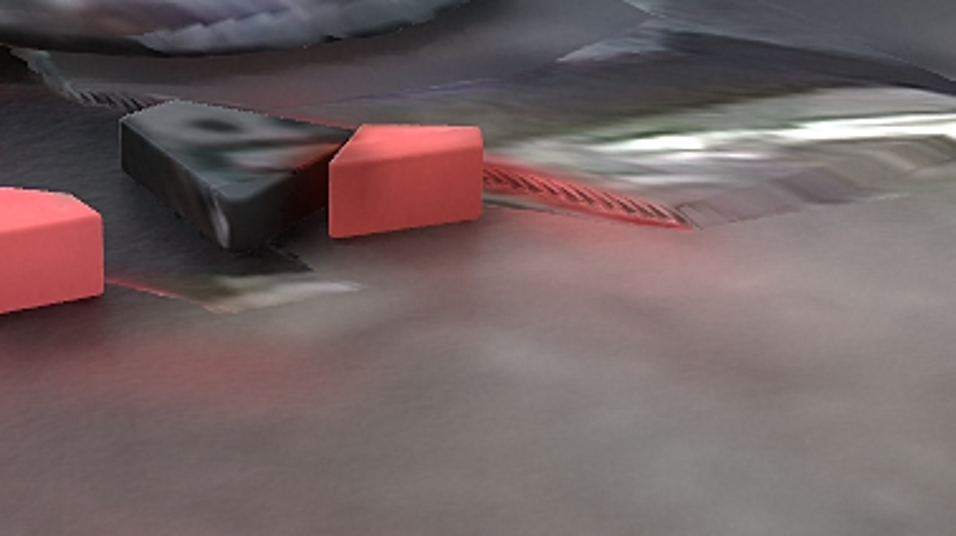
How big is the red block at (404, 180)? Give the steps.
Actual span ≈ 3.2 cm
Edges: (328, 180), (483, 180)
Span in the image = 483 − 328 = 155 px
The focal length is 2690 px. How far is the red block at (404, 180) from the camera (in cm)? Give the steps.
Depth = focal length × actual span ÷ span in the image = 2690 × 3.2 ÷ 155 = 55.5 cm
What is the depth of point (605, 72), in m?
0.628
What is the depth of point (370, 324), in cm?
49.3
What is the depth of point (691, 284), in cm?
52.0
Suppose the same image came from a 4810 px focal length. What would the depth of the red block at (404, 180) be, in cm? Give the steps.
Depth = focal length × actual span ÷ span in the image = 4810 × 3.2 ÷ 155 = 99.3 cm
